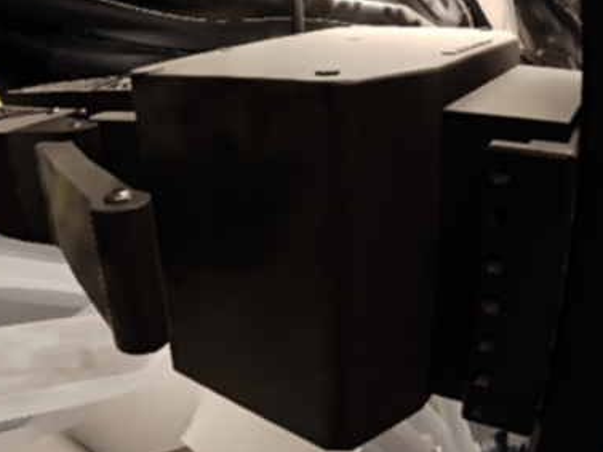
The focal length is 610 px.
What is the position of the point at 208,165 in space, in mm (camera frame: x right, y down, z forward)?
(-12, -8, 81)

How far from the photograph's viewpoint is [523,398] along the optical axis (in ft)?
0.260

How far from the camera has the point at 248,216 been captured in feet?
0.259

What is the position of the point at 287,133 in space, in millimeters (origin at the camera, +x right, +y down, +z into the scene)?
(-2, -11, 70)

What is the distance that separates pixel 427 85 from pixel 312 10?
0.413 metres

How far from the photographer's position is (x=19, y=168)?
12.3 cm

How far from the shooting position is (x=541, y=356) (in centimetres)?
7.6

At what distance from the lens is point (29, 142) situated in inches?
4.70

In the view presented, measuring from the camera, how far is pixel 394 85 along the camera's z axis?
0.069m

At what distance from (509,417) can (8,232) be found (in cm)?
11.6

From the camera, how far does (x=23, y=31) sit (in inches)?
9.70

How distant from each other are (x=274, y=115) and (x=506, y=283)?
0.118 ft

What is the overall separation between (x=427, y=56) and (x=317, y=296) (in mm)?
36

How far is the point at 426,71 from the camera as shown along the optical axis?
71 mm

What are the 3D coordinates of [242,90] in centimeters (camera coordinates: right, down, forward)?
(-0.7, -1.7, 7.2)

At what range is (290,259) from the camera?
0.077 meters

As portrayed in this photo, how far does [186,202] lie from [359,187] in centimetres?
2.9

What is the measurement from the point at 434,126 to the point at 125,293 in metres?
0.047
